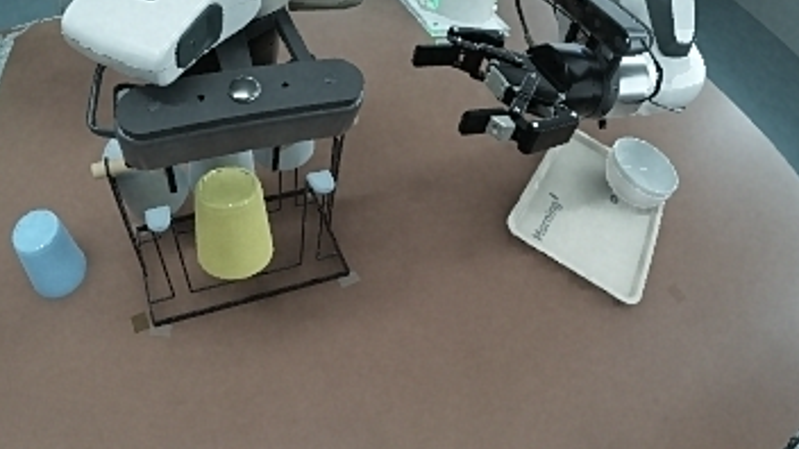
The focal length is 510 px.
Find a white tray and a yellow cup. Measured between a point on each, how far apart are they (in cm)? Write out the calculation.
White tray: at (589, 234), depth: about 68.0 cm
Yellow cup: at (223, 223), depth: about 40.6 cm
Gap in the image plane: about 42.2 cm
Depth gap = 68.0 - 40.6 = 27.4 cm
Total distance = sqrt(gap in the image plane^2 + depth gap^2) = sqrt(42.2^2 + 27.4^2) = 50.3 cm
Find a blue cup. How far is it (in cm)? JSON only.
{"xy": [44, 234], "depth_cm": 44.4}
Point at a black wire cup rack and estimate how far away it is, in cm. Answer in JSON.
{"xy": [153, 218], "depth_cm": 38.7}
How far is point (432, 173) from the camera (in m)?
0.702
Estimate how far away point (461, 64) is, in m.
0.444
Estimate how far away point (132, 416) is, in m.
0.434
